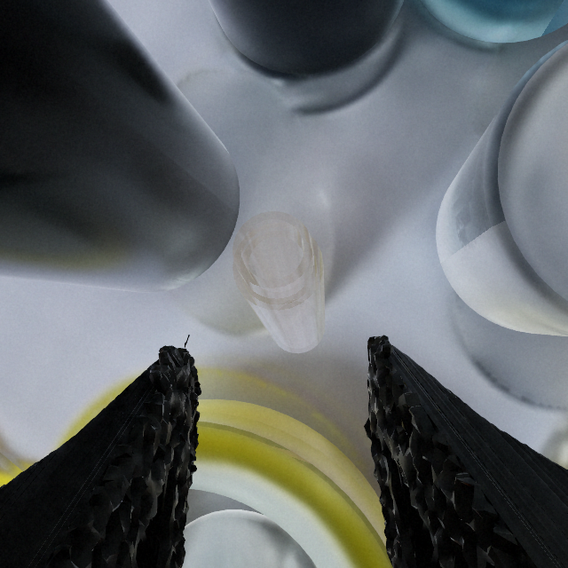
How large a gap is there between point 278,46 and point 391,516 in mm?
127

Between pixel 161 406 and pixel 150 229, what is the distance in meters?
0.051

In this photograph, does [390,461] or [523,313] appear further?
[523,313]

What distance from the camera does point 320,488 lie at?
12.9 centimetres

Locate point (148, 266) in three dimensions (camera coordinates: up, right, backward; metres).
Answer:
(0.004, -0.034, -0.132)

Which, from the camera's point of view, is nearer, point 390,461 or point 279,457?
point 390,461

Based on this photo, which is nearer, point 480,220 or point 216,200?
point 480,220

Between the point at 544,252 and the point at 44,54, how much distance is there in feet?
0.263

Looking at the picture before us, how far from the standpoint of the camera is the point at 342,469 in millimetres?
145

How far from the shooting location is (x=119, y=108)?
0.283 ft

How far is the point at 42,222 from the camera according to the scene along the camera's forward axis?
0.083 m

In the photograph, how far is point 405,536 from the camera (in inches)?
3.12

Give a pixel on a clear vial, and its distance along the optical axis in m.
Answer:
(296, 309), 0.100 m

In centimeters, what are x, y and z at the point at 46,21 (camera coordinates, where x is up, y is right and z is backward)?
(3.2, -2.9, -6.6)

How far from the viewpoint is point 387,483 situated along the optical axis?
0.286 ft

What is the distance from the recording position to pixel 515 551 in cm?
4.5

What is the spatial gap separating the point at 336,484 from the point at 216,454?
0.100 ft

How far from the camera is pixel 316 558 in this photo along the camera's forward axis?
0.421 ft
